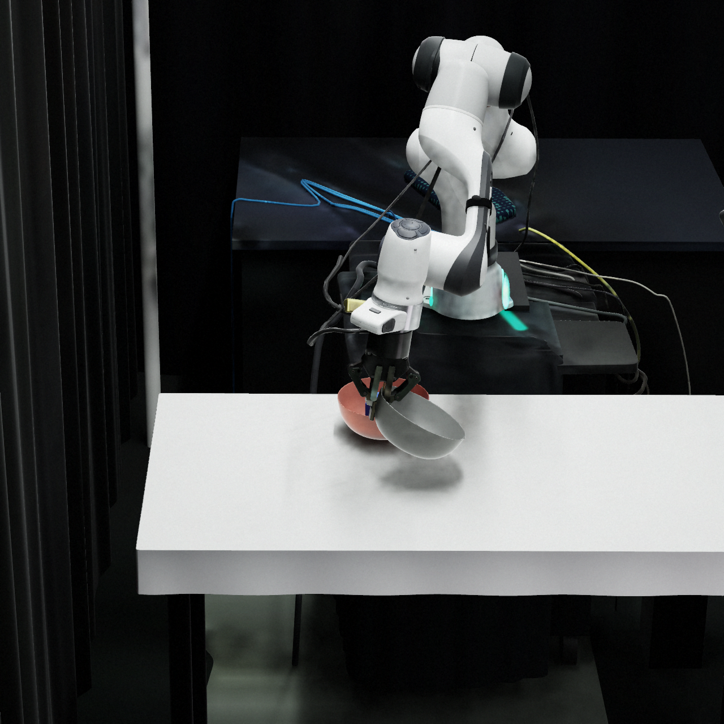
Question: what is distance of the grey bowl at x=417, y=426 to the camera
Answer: About 3.81 m.

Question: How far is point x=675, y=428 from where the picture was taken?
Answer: About 4.13 m.

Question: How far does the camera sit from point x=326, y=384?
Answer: About 5.26 m.

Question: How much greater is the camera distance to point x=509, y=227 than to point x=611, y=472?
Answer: About 1.19 m.

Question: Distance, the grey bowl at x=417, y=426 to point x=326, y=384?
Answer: About 1.47 m.

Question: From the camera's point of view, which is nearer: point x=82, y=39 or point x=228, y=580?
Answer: Point x=228, y=580.

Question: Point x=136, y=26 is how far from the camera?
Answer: About 5.16 m.

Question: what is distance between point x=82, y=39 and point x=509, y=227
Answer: About 1.16 m.

